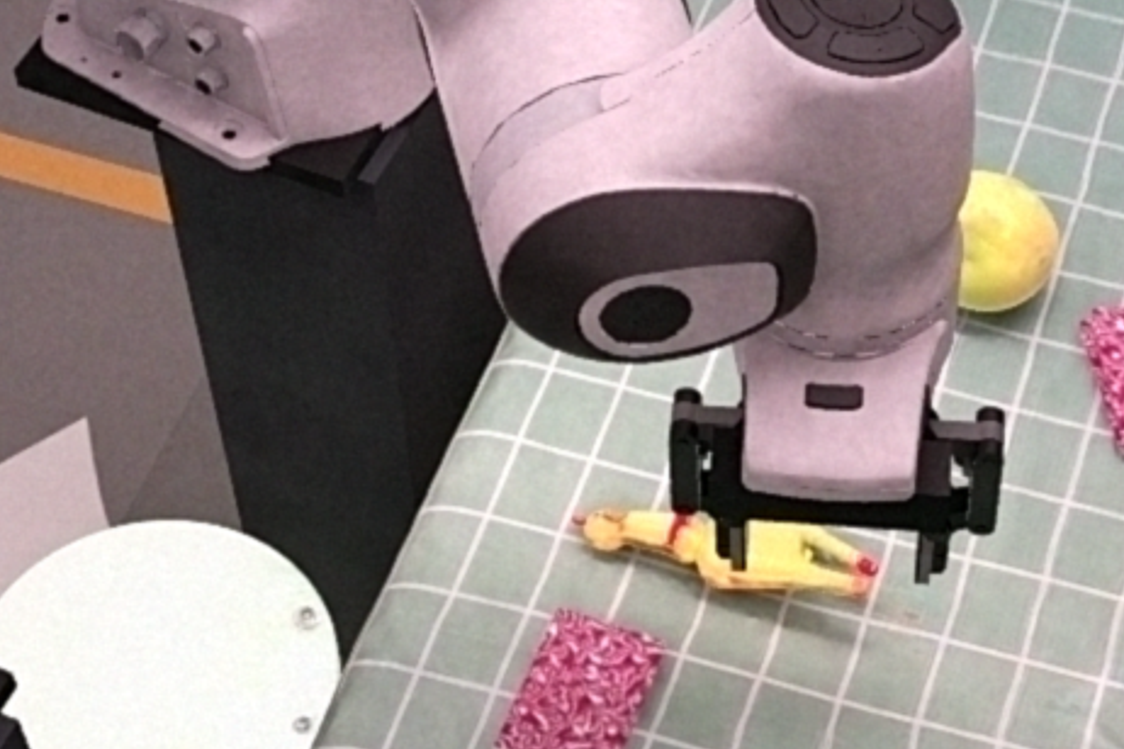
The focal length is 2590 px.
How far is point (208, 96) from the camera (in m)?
1.379
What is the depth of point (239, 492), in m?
1.723
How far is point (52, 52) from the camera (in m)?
1.424
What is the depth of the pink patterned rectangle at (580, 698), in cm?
121.9
